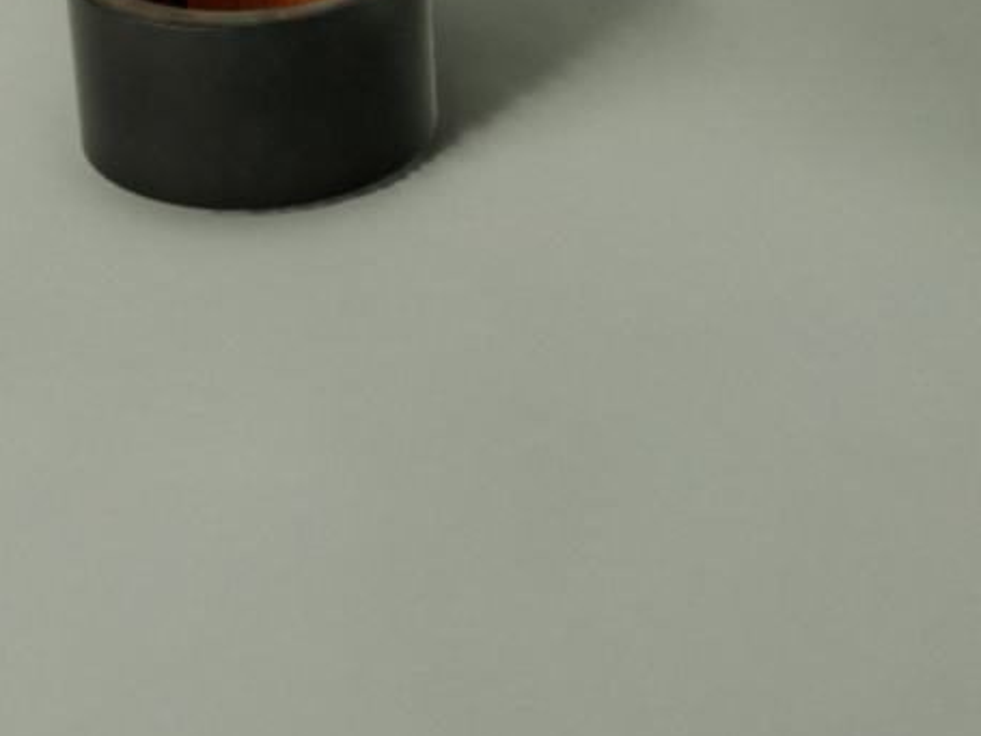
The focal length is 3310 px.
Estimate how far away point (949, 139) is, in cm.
41.2
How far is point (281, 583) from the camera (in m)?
0.336
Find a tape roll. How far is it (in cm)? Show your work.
Position in the image: (283, 48)
Edges: (71, 56), (431, 31)
Apparent span = √((431 − 71)² + (56 − 31)²) = 361 px
True span ≈ 4.5 cm
Depth = focal length × true span / apparent span = 3310 × 4.5 / 361 = 41.3 cm
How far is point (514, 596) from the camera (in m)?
0.332
